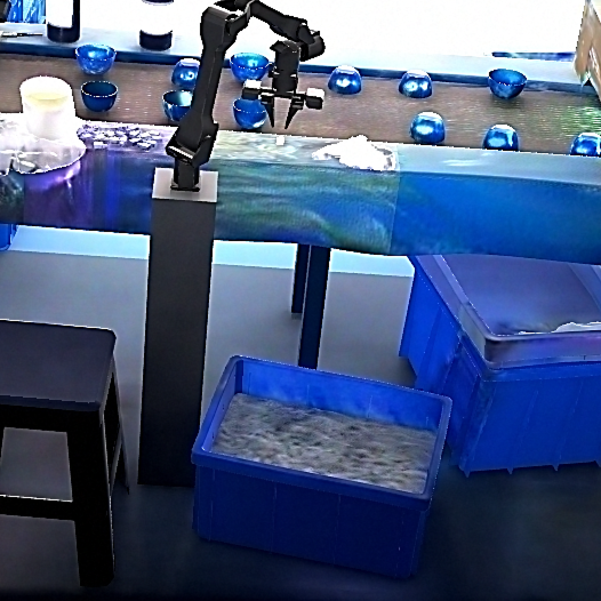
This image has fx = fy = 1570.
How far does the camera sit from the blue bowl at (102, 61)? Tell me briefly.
Roughly 392 cm.
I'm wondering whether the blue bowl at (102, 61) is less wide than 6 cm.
no
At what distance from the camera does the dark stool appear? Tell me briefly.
It's 340 cm away.
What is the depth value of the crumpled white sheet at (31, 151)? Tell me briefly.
354 cm, roughly.
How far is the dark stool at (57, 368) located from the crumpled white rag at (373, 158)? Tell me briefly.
I'd say 86 cm.
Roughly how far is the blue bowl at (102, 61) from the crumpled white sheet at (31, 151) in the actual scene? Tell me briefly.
47 cm
